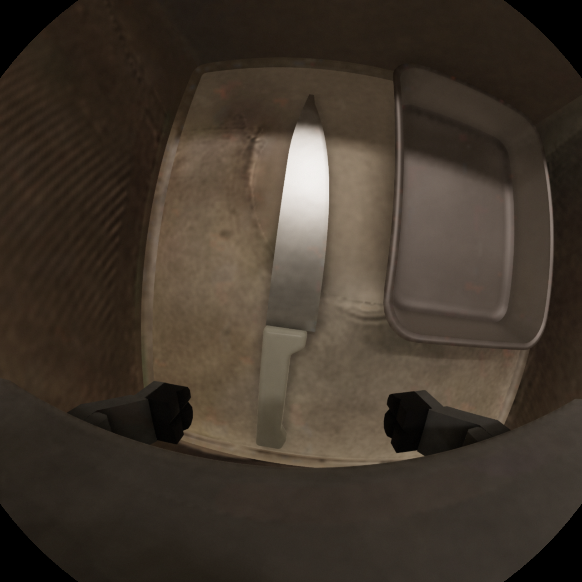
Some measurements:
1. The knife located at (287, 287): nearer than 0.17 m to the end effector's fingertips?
yes
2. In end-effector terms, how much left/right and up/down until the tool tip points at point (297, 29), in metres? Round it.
right: 0.01 m, up: 0.29 m
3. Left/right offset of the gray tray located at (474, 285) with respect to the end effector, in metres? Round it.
right: 0.18 m
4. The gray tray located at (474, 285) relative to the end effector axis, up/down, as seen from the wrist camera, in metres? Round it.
up: 0.04 m
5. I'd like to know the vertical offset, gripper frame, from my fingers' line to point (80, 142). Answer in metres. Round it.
up: 0.15 m
